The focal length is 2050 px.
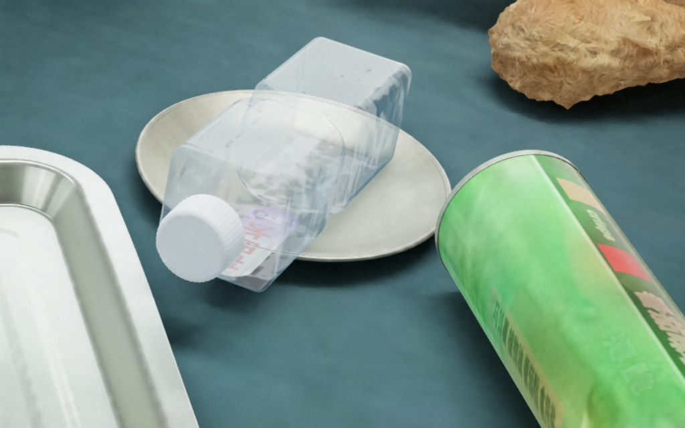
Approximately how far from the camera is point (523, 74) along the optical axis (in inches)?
37.37

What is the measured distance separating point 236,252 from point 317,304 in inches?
2.50

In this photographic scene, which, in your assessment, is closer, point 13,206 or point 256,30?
point 13,206

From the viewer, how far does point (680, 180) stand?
3.056ft

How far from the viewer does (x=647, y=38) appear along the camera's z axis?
0.96 m

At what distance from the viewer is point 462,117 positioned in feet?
3.10

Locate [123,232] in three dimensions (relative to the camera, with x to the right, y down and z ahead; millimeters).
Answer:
(-84, 7, 782)

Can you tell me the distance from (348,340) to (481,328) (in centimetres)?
5.7

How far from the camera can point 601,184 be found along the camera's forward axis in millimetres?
915

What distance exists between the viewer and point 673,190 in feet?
3.03

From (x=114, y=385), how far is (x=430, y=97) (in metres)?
0.29

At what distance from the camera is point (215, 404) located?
73.0 centimetres

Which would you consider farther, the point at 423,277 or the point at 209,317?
the point at 423,277

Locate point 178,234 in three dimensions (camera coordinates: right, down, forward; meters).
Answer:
(-0.059, 0.007, 0.737)

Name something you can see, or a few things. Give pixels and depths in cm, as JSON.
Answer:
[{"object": "clear water bottle", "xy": [307, 117], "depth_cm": 80.0}]

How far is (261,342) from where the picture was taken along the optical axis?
0.77m

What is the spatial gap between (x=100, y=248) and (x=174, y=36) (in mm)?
215

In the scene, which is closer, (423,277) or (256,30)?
(423,277)
